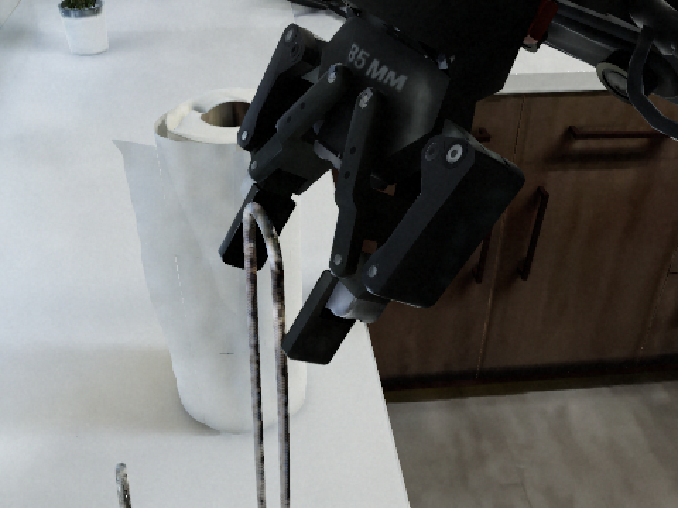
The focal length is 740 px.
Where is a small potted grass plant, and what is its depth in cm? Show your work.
Location: (92, 13)
Opposite edges: (65, 29), (105, 25)
Apparent span = √((105 − 65)² + (29 − 25)²) = 40 px
Physical span ≈ 7.1 cm
Distance from the camera = focal length × physical span ÷ apparent span = 740 × 7.1 ÷ 40 = 131.3 cm
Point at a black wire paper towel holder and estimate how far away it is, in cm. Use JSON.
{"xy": [266, 229], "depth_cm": 28.3}
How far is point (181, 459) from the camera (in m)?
0.63
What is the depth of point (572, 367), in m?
1.81
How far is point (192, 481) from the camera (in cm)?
60.8
